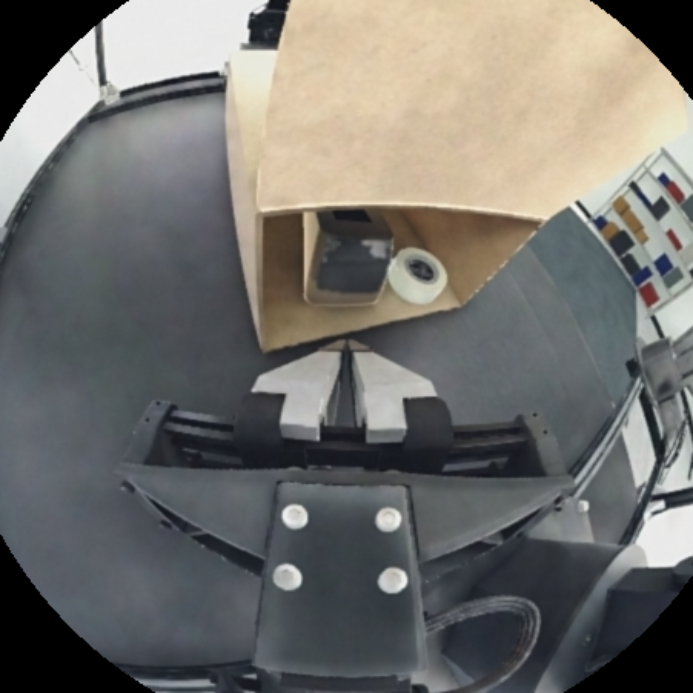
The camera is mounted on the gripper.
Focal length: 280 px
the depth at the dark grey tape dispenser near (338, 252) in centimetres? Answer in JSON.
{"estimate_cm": 17.4}
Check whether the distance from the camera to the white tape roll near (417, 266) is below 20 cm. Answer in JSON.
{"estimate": false}
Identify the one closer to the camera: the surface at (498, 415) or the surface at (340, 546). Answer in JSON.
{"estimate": "surface at (340, 546)"}
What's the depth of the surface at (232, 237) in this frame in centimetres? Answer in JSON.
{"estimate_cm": 22.8}
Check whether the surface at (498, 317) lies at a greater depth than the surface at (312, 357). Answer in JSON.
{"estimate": true}
